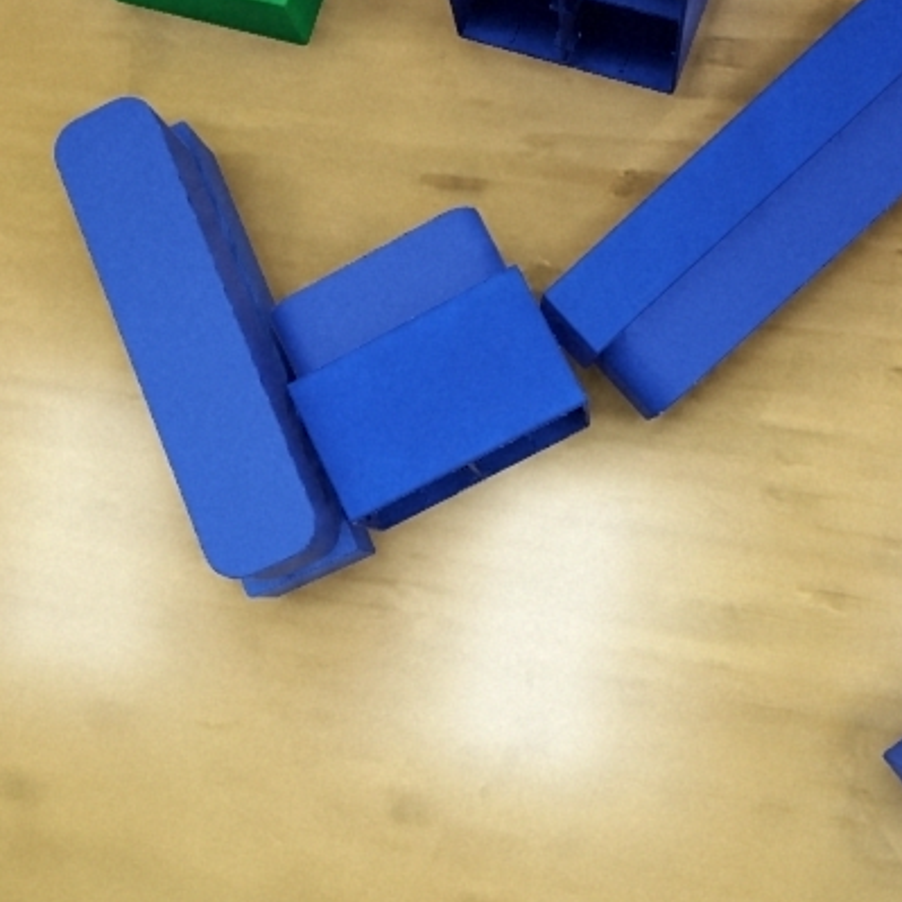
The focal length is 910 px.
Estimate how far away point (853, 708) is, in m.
0.226
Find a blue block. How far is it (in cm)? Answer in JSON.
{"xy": [188, 333], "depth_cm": 21.6}
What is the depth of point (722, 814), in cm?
22.7
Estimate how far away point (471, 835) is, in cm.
23.5
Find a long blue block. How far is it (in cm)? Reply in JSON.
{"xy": [894, 123], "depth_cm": 21.0}
